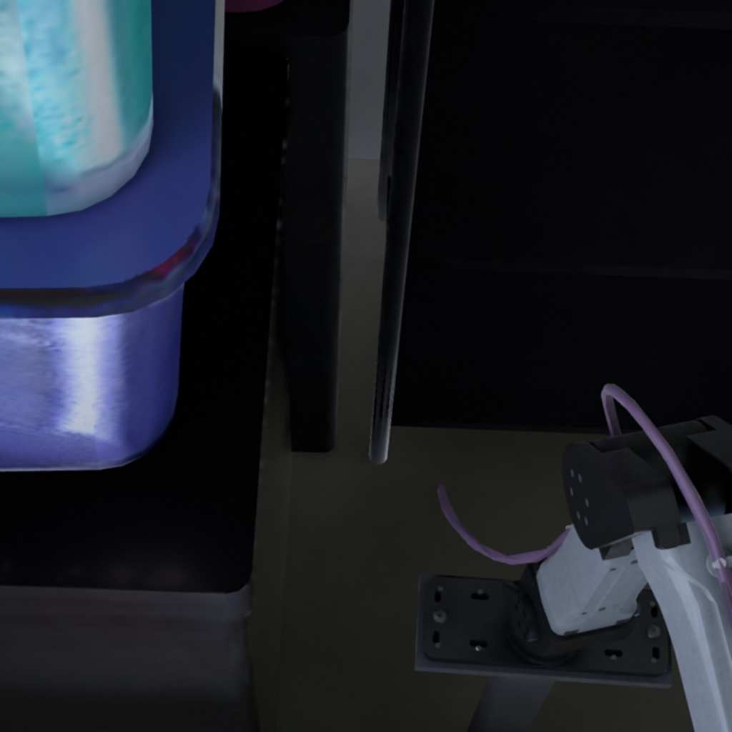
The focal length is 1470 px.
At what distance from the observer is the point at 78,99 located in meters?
0.592

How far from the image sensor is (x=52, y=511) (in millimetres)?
925

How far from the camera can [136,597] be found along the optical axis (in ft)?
3.000

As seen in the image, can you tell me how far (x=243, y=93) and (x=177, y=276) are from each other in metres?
0.448

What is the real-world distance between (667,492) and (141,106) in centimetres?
34.1

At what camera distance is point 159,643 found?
1.027 metres

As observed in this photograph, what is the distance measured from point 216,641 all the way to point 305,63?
0.446m

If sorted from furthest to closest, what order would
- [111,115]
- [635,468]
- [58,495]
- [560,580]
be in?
[560,580]
[58,495]
[635,468]
[111,115]

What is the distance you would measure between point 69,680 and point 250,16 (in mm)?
524

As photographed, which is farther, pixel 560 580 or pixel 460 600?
pixel 460 600

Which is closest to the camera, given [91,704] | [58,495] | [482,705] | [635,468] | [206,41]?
[206,41]

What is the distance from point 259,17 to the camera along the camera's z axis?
111.8cm

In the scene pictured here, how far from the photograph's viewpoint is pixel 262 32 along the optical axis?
111.1 cm

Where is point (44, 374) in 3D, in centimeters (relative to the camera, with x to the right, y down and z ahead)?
(-16.8, 0.5, 77.0)

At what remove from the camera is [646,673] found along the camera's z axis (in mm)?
1191

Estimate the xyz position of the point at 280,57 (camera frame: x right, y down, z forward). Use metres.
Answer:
(-0.064, -0.231, 1.099)

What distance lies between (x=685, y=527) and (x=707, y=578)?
0.094 feet

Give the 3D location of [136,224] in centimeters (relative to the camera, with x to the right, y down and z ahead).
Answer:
(-10.3, -6.4, 66.2)

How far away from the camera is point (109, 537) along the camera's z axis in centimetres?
91.8

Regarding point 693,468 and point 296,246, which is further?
point 296,246

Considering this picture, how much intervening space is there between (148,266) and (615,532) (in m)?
0.309

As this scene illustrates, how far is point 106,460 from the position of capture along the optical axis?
910 mm

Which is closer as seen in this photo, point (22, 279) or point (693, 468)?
point (22, 279)
